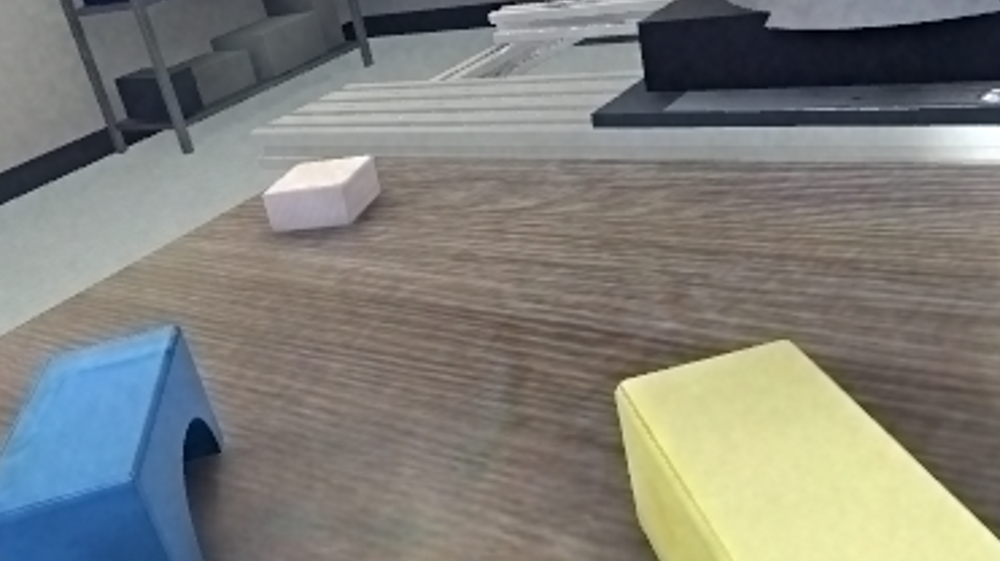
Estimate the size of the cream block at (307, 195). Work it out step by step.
Real size ≈ 4.1 cm
Edge pixels: (264, 200), (379, 188)
Size in the image = √((379 − 264)² + (200 − 188)²) = 116 px
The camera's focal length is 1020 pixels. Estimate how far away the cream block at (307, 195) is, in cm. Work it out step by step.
Depth = focal length × real size ÷ size in the image = 1020 × 4.1 ÷ 116 = 36.1 cm
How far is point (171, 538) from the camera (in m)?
0.176
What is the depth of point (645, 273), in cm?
26.1
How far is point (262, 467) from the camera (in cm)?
21.9
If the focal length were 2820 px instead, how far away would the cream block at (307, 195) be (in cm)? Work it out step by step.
Depth = focal length × real size ÷ size in the image = 2820 × 4.1 ÷ 116 = 99.7 cm
